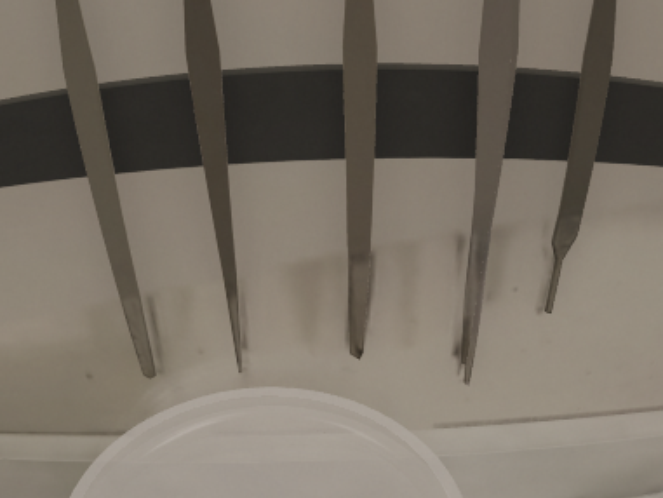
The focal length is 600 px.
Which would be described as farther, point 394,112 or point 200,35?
point 394,112

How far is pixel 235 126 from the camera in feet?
0.597

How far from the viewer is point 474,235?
0.194 m

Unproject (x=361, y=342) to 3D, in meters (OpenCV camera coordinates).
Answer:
(0.011, 0.035, 0.225)

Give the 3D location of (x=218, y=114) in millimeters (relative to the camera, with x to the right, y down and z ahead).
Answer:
(-33, -41, 175)

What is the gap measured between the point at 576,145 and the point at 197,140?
122 mm

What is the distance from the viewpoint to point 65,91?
0.175 metres

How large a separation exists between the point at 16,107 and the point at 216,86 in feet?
0.219

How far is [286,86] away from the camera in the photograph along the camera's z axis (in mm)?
176

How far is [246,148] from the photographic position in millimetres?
186

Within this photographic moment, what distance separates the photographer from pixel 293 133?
0.605 ft

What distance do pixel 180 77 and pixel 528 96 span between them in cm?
10.8

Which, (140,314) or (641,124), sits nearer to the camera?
(641,124)

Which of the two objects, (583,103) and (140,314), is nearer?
(583,103)

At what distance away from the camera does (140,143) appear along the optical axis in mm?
182

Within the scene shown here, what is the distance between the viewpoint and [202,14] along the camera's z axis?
159 mm

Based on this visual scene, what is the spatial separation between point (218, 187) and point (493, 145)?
8.7cm
